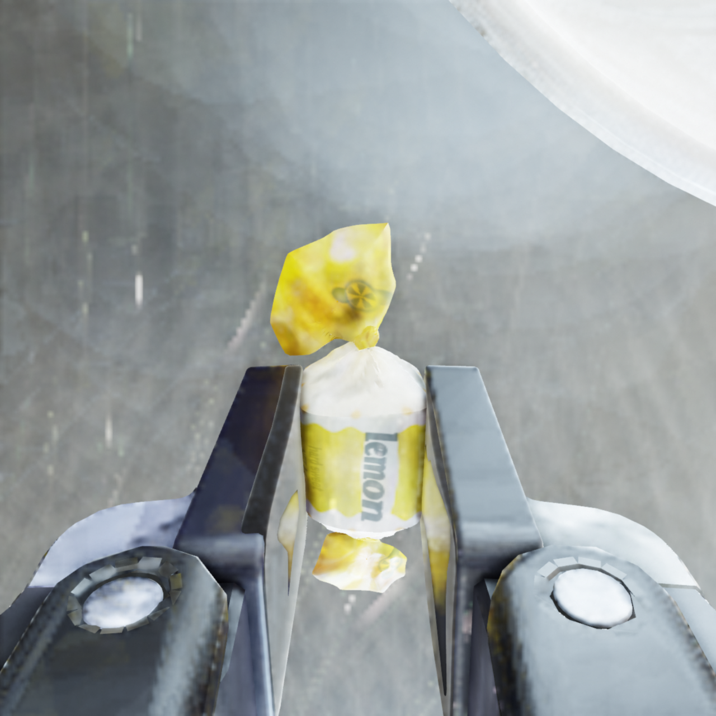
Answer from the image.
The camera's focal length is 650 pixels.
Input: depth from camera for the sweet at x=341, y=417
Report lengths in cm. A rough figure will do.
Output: Close to 7 centimeters.
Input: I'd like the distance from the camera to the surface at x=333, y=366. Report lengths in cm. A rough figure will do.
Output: 8 centimeters from the camera.
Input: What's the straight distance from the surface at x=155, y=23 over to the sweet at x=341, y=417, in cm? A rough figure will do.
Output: That's roughly 9 centimeters.
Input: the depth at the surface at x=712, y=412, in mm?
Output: That's 156 millimeters.
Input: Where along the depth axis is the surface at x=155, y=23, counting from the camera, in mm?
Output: The surface at x=155, y=23 sits about 121 millimeters away.
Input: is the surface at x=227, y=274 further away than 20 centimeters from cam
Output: no
